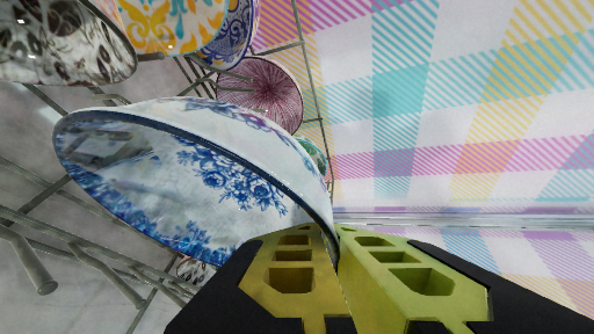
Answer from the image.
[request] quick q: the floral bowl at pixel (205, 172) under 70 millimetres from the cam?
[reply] No
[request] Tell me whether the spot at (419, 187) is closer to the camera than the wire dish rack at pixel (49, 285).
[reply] No
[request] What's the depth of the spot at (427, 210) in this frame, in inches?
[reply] Somewhere near 21.0 inches.
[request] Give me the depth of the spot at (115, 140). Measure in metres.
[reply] It's roughly 0.073 metres from the lens.
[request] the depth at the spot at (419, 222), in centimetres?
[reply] I'd estimate 52.0 centimetres.
